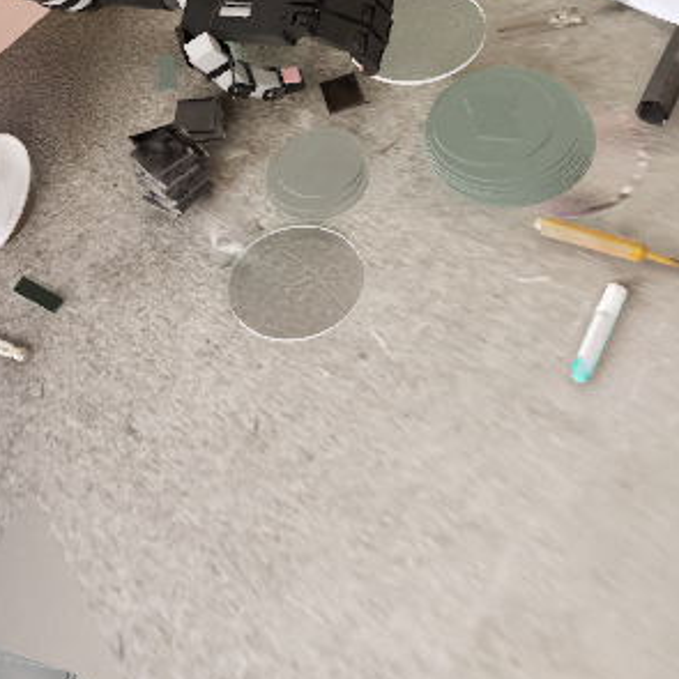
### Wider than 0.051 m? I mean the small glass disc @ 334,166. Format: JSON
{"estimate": true}

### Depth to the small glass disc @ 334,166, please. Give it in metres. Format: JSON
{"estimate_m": 1.39}

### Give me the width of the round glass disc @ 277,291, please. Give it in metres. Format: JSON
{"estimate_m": 0.15}

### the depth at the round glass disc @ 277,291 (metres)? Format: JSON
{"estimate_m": 1.31}

